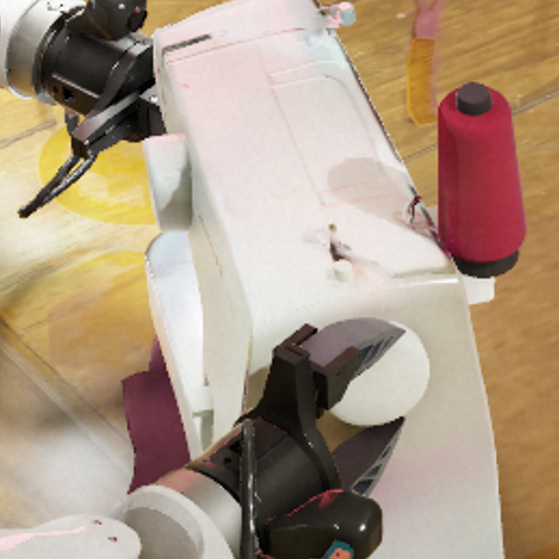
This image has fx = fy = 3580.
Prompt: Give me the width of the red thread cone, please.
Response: Around 5 cm across.

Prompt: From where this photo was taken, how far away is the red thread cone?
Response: Somewhere near 204 cm.

